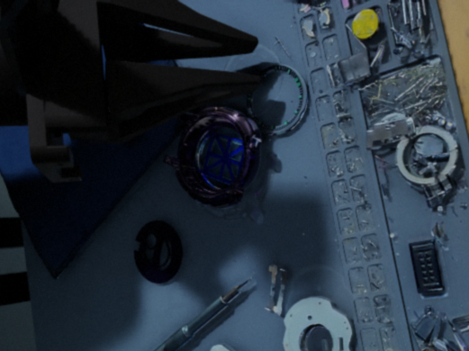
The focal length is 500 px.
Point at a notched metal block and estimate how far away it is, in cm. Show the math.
Position in the image: (375, 133)
Edges: (366, 139), (413, 122)
Size in the image = √((413 - 366)² + (139 - 122)²) = 50 px
True size ≈ 2.4 cm
Depth = focal length × true size / size in the image = 500 × 2.4 / 50 = 24.0 cm
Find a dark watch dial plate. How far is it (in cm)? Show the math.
Position in the image: (163, 232)
Edges: (158, 220), (158, 283)
Size in the image = 283 - 220 = 63 px
True size ≈ 3.8 cm
Depth = focal length × true size / size in the image = 500 × 3.8 / 63 = 30.2 cm
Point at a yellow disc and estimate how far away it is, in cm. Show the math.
Position in the image: (369, 20)
Edges: (354, 36), (377, 13)
Size in the image = √((377 - 354)² + (36 - 13)²) = 33 px
True size ≈ 1.5 cm
Depth = focal length × true size / size in the image = 500 × 1.5 / 33 = 22.7 cm
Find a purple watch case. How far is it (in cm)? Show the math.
Position in the image: (206, 167)
Edges: (199, 202), (228, 108)
Size in the image = √((228 - 199)² + (202 - 108)²) = 98 px
True size ≈ 5.4 cm
Depth = focal length × true size / size in the image = 500 × 5.4 / 98 = 27.6 cm
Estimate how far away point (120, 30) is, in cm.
22.5
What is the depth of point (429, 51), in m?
0.23
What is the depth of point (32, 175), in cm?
35.2
